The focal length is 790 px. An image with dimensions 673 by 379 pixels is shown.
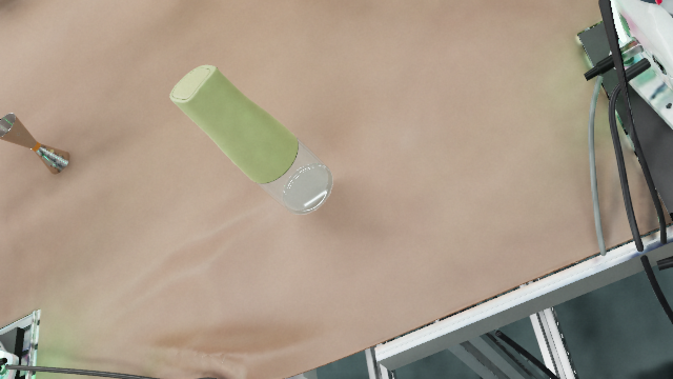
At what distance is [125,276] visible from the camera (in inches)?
43.00

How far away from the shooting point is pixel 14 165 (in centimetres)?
140.4

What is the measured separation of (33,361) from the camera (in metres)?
1.109

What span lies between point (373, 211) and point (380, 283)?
0.095 metres

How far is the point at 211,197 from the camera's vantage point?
108.0cm

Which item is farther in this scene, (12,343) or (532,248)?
(12,343)

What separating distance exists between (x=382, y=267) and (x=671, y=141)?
1.050ft

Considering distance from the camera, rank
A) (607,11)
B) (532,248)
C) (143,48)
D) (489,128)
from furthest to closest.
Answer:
(143,48), (489,128), (532,248), (607,11)

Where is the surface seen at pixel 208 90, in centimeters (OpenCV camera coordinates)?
(-13.1, -10.2, 81.7)

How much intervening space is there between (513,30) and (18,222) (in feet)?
2.795

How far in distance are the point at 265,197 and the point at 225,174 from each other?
9.4cm

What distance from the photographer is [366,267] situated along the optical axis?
88.2cm

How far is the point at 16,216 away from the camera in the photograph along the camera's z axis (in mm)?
1317

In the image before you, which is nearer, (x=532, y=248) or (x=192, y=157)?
(x=532, y=248)

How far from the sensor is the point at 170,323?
99.9 centimetres

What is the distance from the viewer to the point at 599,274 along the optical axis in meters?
0.744

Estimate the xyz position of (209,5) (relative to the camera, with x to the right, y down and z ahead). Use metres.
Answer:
(-0.212, -0.307, 1.328)

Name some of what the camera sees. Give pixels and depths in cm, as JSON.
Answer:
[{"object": "metal jigger", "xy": [12, 124], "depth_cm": 127.0}, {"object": "green bottle", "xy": [299, 195], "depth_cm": 93.4}]
